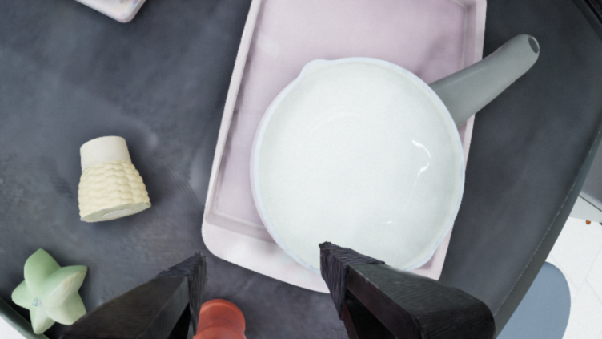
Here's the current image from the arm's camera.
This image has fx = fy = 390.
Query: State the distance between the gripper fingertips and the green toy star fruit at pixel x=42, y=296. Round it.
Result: It measures 13 centimetres.
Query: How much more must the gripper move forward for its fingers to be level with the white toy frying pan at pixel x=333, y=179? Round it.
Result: It's 7 centimetres.
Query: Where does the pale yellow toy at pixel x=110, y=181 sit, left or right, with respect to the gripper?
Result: I'm going with left.
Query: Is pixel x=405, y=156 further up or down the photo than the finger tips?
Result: In the photo, pixel x=405, y=156 appears further up.
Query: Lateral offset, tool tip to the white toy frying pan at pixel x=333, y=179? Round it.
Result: About 4 centimetres to the right.
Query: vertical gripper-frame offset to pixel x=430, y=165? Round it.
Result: Go 1 centimetre up.
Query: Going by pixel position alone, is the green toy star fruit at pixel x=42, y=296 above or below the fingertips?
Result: In the image, the green toy star fruit at pixel x=42, y=296 is below the fingertips.
